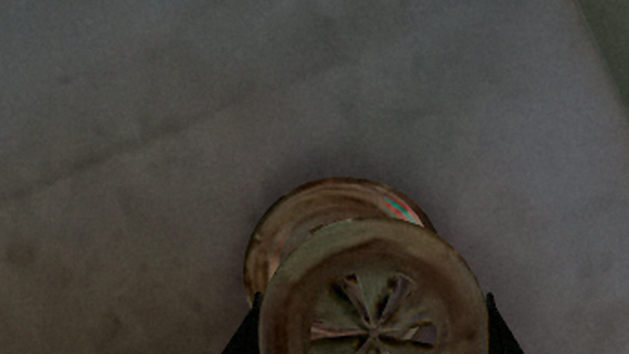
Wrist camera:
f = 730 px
(1) Please report the distance between the lens and the slotted disc seen at (x=406, y=252). Use inches.
Solution: ~4.6 inches
(2) Please report the distance between the lens and the point at (x=68, y=30). Use inches.
Solution: ~6.2 inches
(3) Please report the distance between the lens and the point at (x=189, y=349). Use inches.
Solution: ~5.9 inches
(4) Please report the distance between the lens and the point at (x=112, y=349). Use inches.
Solution: ~5.9 inches
(5) Please report the distance between the lens and the point at (x=50, y=303). Use inches.
Solution: ~6.0 inches
